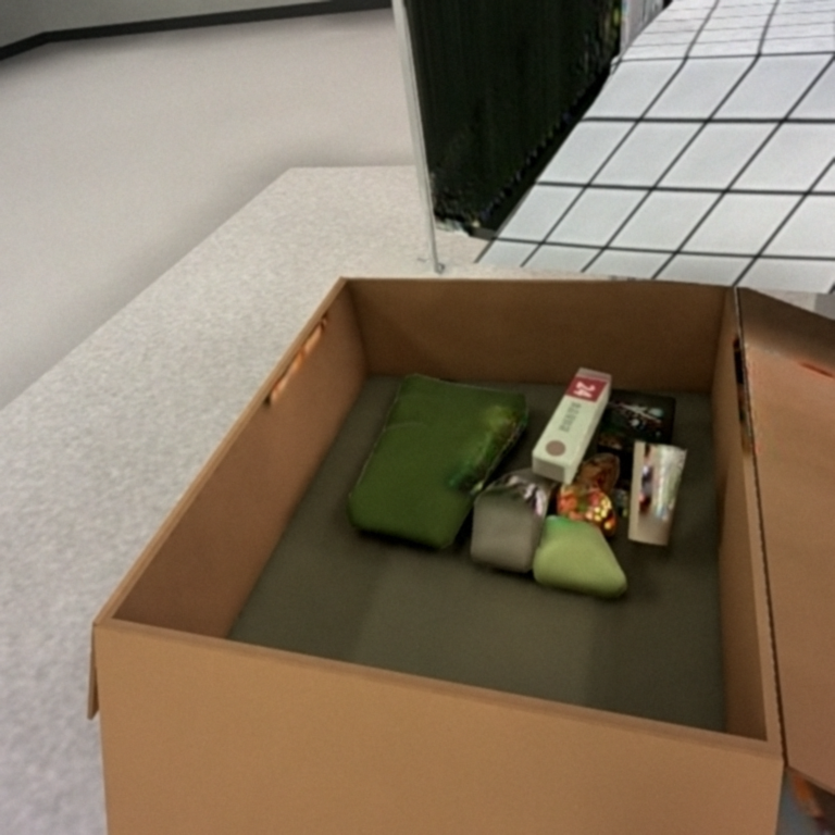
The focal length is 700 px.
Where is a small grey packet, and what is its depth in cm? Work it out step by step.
Pixel: (505, 546)
Endpoints: (474, 503), (541, 527)
Span in the image = sqrt((541 - 474)^2 + (527 - 503)^2) = 71 px
Actual span: about 6.3 cm
Distance = focal length * actual span / span in the image = 700 * 6.3 / 71 = 62.1 cm
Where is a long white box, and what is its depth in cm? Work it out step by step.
Pixel: (570, 435)
Endpoints: (552, 415), (593, 433)
Span in the image = sqrt((593 - 552)^2 + (433 - 415)^2) = 45 px
Actual span: about 4.2 cm
Distance = focal length * actual span / span in the image = 700 * 4.2 / 45 = 65.3 cm
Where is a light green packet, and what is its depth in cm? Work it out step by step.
Pixel: (560, 558)
Endpoints: (538, 548), (618, 564)
Span in the image = sqrt((618 - 538)^2 + (564 - 548)^2) = 82 px
Actual span: about 6.3 cm
Distance = focal length * actual span / span in the image = 700 * 6.3 / 82 = 53.8 cm
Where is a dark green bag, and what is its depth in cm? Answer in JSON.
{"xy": [421, 463], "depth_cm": 65.4}
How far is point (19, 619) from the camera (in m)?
1.046
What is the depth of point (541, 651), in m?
0.539
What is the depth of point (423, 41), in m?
1.363
